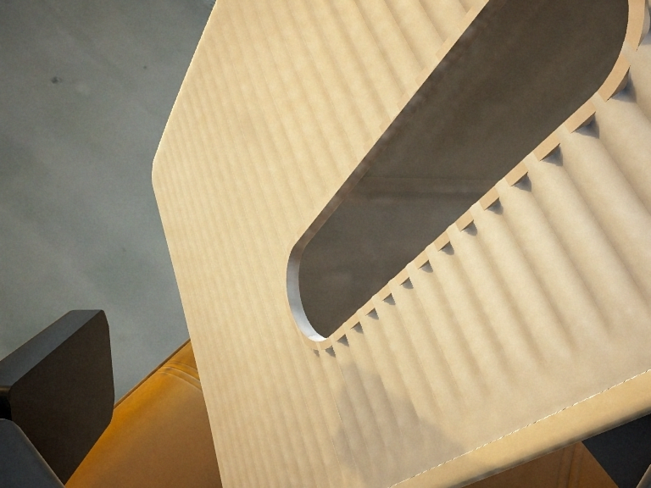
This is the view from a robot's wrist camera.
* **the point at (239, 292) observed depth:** 177 millimetres
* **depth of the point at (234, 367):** 183 millimetres
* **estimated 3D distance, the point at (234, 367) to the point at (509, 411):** 104 millimetres
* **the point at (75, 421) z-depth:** 99 millimetres
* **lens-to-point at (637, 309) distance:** 79 millimetres
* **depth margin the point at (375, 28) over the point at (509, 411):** 24 millimetres
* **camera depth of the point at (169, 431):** 327 millimetres
